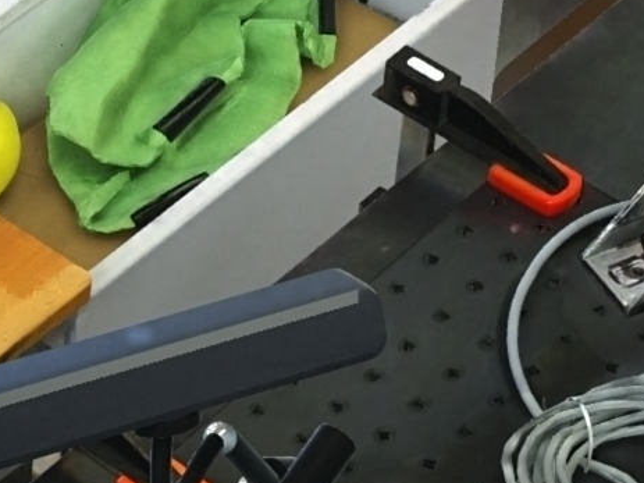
Camera distance of the surface at <399, 53>, in feet?
about 7.8 feet
What distance separates the grey cable at <536, 409> from the green cloth at <132, 95>, in feet?
about 1.6 feet
Is the green cloth at <132, 95> at a shallower depth than the grey cable at <536, 409>? Reply YES or NO.
NO
Depth to the surface at <305, 16>, please. (in feet)
about 9.1 feet
What's the z-distance of the surface at <235, 248> from the camera, in feet?
about 8.6 feet
Length of the straight line joining the surface at <224, 325> and the surface at <18, 135>, in feet?
about 2.7 feet
